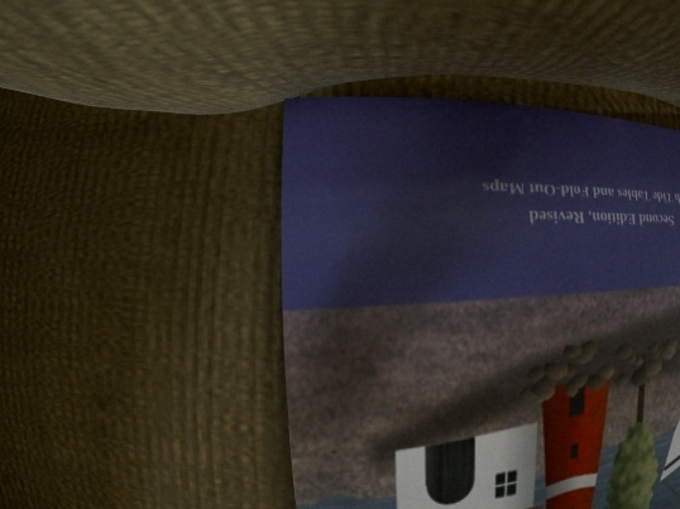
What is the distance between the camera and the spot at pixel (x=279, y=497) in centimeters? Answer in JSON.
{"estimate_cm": 9.8}

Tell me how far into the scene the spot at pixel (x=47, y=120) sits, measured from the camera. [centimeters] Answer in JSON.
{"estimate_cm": 11.6}

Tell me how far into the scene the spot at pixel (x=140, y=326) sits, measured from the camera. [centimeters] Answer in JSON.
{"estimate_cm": 10.3}

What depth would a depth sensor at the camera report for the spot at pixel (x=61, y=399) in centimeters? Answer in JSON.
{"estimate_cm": 10.2}

